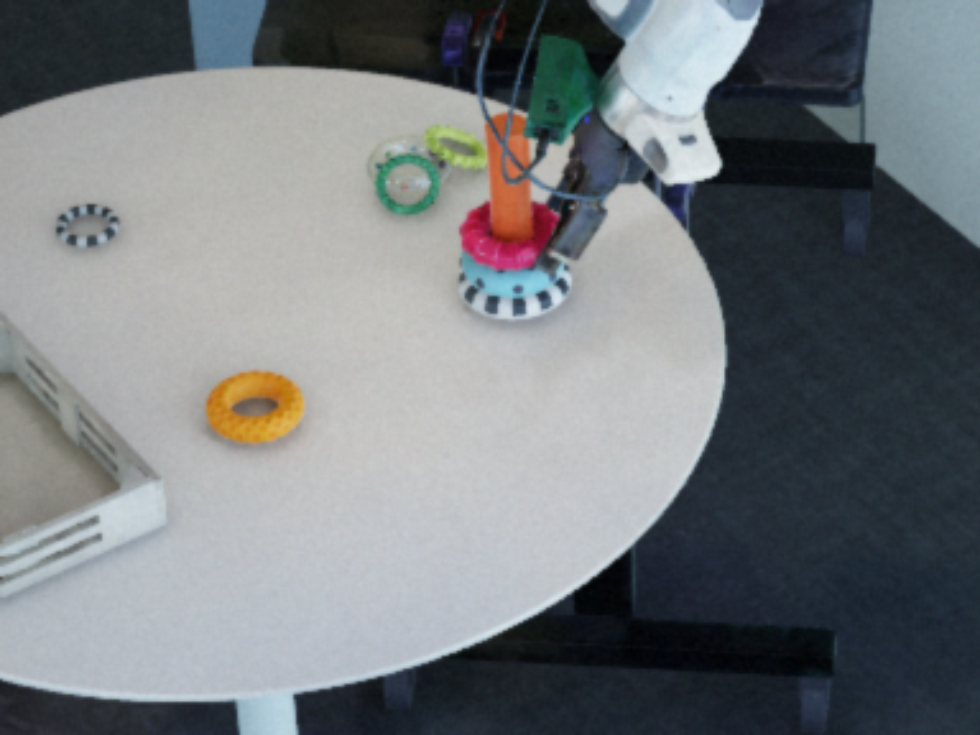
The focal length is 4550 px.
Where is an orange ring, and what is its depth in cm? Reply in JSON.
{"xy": [243, 424], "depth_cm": 409.0}
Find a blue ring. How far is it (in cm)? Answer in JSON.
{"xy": [498, 287], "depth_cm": 420.4}
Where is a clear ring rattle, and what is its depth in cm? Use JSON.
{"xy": [401, 146], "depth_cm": 442.0}
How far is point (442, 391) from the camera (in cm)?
415.6
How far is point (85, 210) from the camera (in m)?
4.367
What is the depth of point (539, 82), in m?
4.091
